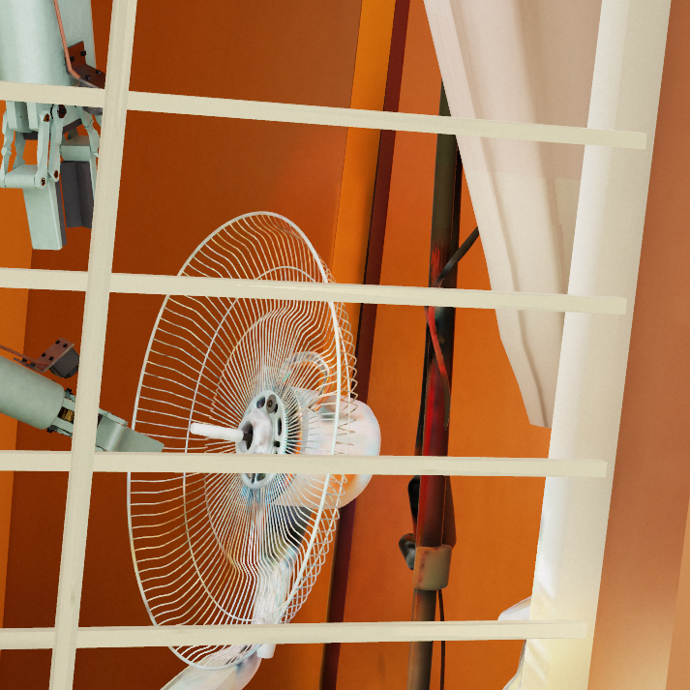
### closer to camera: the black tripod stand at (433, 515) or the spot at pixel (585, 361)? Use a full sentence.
In the depth comparison of the black tripod stand at (433, 515) and the spot at pixel (585, 361), the closer one is the spot at pixel (585, 361).

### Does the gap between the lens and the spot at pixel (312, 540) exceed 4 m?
no

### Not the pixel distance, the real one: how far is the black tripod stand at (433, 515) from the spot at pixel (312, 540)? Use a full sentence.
The actual distance between the black tripod stand at (433, 515) and the spot at pixel (312, 540) is close to 0.12 m.

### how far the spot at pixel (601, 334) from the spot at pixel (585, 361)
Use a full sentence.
A straight line from the spot at pixel (601, 334) to the spot at pixel (585, 361) would be 0.02 m long.

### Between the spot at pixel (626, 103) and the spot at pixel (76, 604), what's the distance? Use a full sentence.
Taking depth into account, the spot at pixel (626, 103) and the spot at pixel (76, 604) are 0.47 m apart.

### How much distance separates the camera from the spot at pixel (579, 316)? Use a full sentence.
By my estimate, the spot at pixel (579, 316) is 1.73 m from the camera.

